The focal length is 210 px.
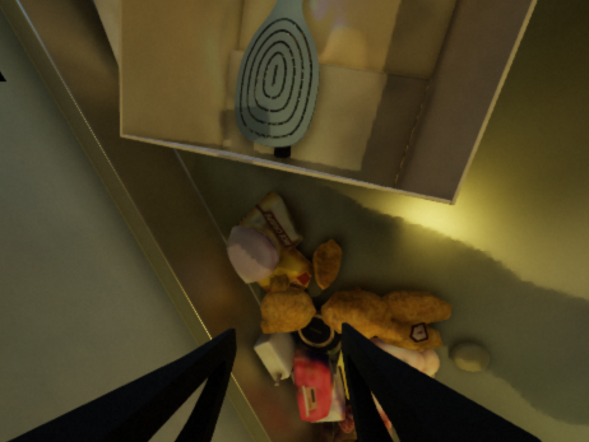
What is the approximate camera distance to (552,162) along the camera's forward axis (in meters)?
0.201

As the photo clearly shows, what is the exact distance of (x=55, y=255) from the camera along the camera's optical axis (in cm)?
17.2

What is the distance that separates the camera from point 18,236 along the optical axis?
0.160 metres

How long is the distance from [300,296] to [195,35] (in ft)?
0.908

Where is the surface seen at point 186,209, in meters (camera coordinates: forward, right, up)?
(0.273, -0.139, 0.014)

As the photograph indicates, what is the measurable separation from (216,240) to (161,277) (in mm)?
85

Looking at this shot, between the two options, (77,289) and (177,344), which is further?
(177,344)

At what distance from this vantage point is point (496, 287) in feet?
0.760

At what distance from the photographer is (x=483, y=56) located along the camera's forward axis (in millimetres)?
111

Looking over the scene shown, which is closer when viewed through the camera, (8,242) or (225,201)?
(8,242)

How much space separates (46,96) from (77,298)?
208 millimetres

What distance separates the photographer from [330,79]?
0.204 meters

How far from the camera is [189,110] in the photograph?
196 millimetres

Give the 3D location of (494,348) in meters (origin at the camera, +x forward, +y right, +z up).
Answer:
(0.243, 0.252, -0.161)

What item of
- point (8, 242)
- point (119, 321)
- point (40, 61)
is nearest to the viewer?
point (8, 242)

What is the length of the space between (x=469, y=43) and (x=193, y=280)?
0.311m

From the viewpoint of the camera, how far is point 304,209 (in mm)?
273
